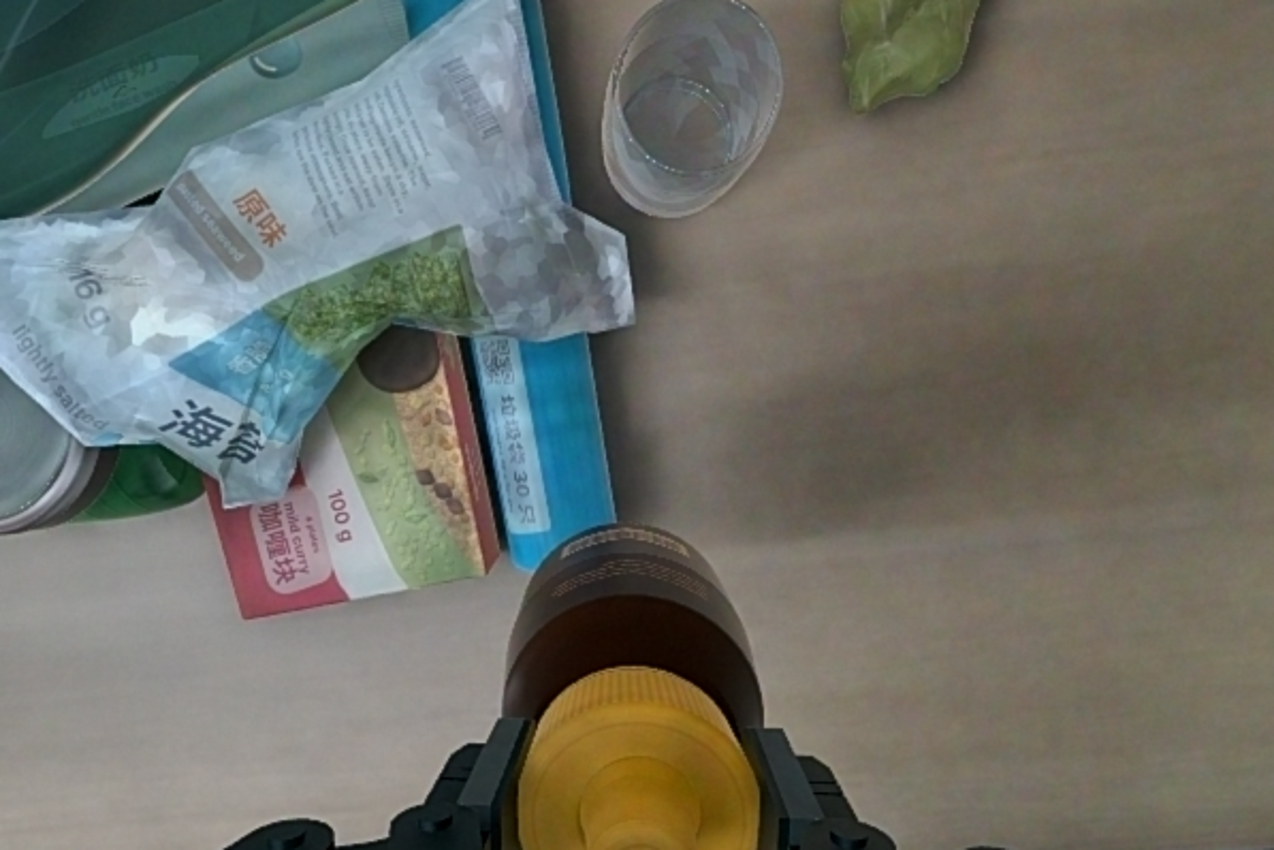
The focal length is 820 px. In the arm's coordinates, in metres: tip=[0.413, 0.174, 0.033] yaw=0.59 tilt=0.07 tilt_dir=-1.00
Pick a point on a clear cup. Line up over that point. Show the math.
Clear cup: pixel (673, 135)
Spot straight below the gripper: (637, 768)
Gap right in the picture ≈ 0.009 m
Gap up in the picture ≈ 0.152 m
Picture right, in the arm's axes = (cos(yaw), sin(yaw)) = (cos(0.59), sin(0.59)) = (0.831, 0.556)
Picture up, in the arm's axes = (-sin(yaw), cos(yaw)) = (-0.556, 0.831)
Move = gap right × picture right + gap up × picture up = 0.009 × (0.831, 0.556) + 0.152 × (-0.556, 0.831) = (-0.077, 0.131) m
New position = tip + move = (0.413, 0.174) + (-0.077, 0.131) = (0.336, 0.305) m
Length of the move = √((-0.077)² + 0.131²) = 0.152 m
Lined up before the move (within 0.02 m)? 0.152 ≥ 0.02, so no
